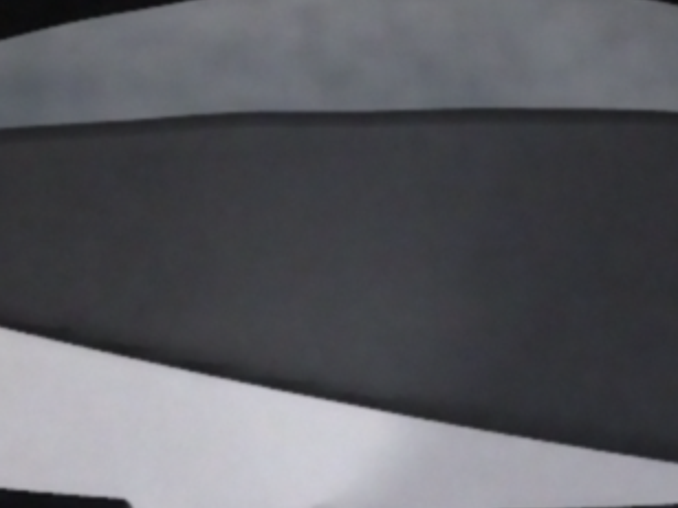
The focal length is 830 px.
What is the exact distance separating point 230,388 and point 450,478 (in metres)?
0.06

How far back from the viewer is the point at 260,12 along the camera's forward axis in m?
1.04

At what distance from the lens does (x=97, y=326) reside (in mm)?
209

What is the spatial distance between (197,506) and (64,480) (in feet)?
0.11

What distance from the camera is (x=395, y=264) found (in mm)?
215

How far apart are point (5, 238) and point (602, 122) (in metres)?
0.17

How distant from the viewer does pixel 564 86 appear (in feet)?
3.40

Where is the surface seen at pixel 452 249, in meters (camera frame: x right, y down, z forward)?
(0.029, -0.001, 0.215)

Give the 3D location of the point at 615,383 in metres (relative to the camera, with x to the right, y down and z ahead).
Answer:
(0.074, 0.034, 0.213)

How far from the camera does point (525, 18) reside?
1.05 meters

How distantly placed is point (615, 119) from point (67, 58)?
0.92 meters

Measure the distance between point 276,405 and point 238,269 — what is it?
37 mm

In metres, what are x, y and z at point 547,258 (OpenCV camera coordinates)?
(0.055, 0.001, 0.216)

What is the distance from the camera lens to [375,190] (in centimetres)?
21.7

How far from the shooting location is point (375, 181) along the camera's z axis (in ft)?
0.71

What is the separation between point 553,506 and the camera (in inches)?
7.86

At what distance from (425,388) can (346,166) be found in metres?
0.06

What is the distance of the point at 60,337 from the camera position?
0.684 ft
